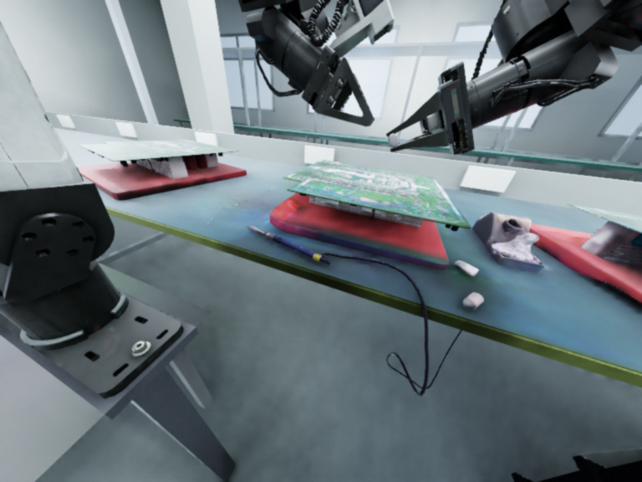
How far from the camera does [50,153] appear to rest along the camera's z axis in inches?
5.38

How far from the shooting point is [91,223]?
16.1 cm

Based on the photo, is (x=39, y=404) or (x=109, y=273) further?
(x=109, y=273)

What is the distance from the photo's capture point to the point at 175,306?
21.34 inches

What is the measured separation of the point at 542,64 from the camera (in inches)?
7.97

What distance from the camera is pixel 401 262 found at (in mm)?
349

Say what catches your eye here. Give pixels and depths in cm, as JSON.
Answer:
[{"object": "soldering iron stand", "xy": [490, 228], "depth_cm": 41.3}, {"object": "circuit board", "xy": [171, 154], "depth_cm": 57.1}, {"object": "red slab", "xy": [329, 229], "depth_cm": 39.2}]

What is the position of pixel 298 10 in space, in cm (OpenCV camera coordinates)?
(-3.2, -33.7, 28.0)

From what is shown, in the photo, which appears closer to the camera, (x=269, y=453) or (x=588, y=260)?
(x=588, y=260)

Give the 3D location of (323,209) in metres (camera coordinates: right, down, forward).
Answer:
(0.005, -0.078, 0.473)

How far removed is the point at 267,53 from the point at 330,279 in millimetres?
352

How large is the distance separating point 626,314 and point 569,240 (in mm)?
203

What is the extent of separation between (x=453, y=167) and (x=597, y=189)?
0.448 meters

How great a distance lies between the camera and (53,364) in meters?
0.173

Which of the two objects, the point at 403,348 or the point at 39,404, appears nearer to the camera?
the point at 39,404

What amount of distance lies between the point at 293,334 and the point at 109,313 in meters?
0.929

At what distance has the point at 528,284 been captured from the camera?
1.053 feet

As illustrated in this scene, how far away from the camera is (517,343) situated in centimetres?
24.2
